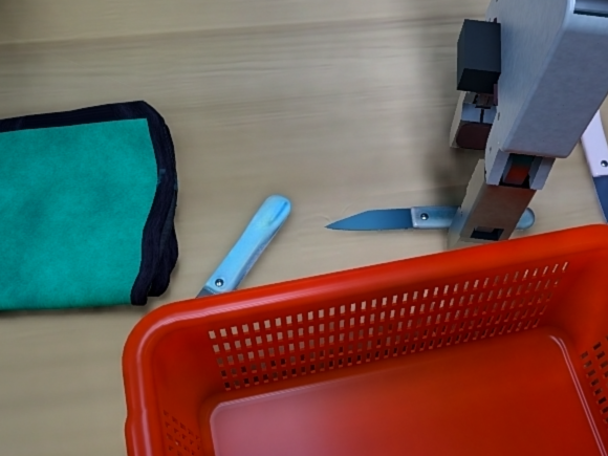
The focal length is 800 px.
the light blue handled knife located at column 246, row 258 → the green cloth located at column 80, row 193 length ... 135 mm
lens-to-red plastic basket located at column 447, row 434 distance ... 563 mm
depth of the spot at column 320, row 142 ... 676 mm
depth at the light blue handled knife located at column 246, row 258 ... 612 mm
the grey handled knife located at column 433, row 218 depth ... 637 mm
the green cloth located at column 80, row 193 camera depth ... 605 mm
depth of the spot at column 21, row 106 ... 678 mm
